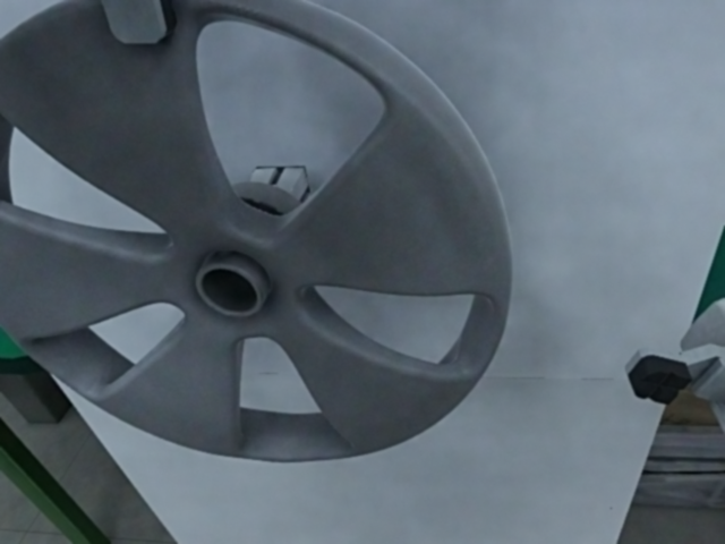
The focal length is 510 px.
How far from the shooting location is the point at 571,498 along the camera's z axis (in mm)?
560

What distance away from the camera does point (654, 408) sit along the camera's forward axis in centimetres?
45.2

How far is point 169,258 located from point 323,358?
9.8 centimetres

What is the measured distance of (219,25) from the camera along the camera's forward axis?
1.002 ft

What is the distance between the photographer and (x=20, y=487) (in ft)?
3.42

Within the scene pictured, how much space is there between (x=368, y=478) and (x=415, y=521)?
10.7 cm

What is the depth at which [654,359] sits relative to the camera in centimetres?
21.5

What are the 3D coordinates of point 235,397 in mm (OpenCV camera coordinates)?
(-80, 78, 316)

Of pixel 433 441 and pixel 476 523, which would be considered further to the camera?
pixel 476 523

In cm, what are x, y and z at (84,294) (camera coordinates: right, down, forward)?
(-15.0, 1.2, 27.4)

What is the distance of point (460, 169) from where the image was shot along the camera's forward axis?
204 millimetres

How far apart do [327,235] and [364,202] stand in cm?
2.9

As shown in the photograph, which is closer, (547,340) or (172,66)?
(172,66)

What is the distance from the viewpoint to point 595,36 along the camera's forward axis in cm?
28.3

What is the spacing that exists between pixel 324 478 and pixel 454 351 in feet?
1.26

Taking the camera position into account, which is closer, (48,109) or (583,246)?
(48,109)

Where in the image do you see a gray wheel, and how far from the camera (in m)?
(141, 96), 0.199 m

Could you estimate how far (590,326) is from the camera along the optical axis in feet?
1.33
